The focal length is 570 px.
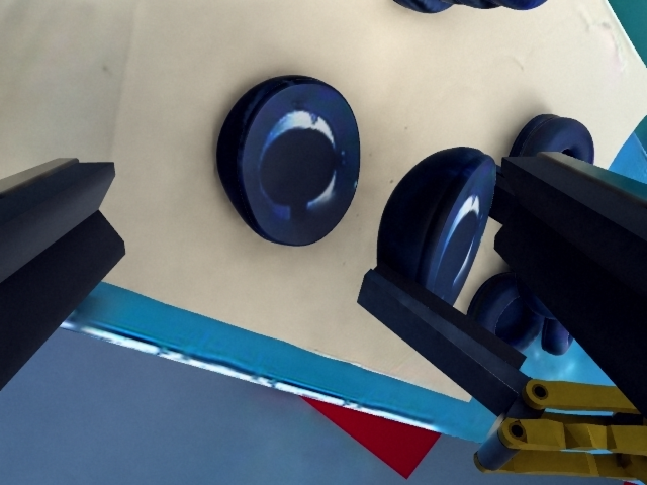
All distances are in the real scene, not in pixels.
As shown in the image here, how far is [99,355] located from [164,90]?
38.25 inches

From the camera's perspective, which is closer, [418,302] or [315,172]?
[418,302]

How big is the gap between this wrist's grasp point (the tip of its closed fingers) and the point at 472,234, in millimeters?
159

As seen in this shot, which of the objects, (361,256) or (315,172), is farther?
(361,256)

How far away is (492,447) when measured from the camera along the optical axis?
0.200 metres

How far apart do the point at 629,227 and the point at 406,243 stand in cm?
15.6

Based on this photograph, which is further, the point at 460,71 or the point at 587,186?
the point at 460,71

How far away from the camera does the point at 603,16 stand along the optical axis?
45.6 centimetres

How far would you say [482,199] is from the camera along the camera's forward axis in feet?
0.863

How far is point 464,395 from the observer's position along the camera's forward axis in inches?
21.03

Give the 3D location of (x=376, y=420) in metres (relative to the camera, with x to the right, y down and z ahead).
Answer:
(0.161, 0.540, 1.739)

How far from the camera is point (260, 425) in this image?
145.7 centimetres

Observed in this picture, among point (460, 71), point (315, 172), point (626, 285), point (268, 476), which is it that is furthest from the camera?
point (268, 476)

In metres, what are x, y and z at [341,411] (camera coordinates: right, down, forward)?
(0.050, 0.478, 1.623)

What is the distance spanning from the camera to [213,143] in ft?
0.977

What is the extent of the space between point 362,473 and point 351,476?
0.047m

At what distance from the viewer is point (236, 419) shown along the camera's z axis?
4.593ft

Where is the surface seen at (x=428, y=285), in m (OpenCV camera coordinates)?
(0.043, 0.018, 0.235)

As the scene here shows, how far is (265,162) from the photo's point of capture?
293 mm

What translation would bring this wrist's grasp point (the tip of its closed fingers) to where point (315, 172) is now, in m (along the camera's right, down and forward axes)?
(-0.001, -0.027, 0.183)

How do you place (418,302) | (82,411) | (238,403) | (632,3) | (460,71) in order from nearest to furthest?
(418,302) < (460,71) < (632,3) < (82,411) < (238,403)

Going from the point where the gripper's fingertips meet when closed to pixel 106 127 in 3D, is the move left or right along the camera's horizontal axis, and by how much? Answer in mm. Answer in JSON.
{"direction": "left", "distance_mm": 96}

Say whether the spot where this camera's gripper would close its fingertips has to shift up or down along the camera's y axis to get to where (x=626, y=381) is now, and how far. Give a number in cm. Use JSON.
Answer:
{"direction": "down", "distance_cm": 2.9}

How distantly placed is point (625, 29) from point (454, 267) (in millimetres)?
365

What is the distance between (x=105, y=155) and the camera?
0.267 meters

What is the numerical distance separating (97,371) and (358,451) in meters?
0.905
